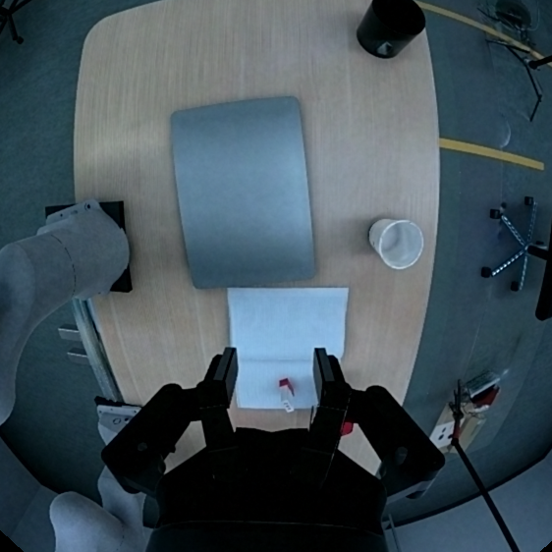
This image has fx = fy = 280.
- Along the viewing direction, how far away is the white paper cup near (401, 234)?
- Roughly 43.0 centimetres.
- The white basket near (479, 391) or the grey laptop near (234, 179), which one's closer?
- The grey laptop is nearer the lens.
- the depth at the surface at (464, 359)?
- The surface at (464, 359) sits about 140.7 centimetres away.
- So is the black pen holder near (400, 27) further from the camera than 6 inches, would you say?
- Yes.
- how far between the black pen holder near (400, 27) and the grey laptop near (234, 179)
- I get 41.2 centimetres.
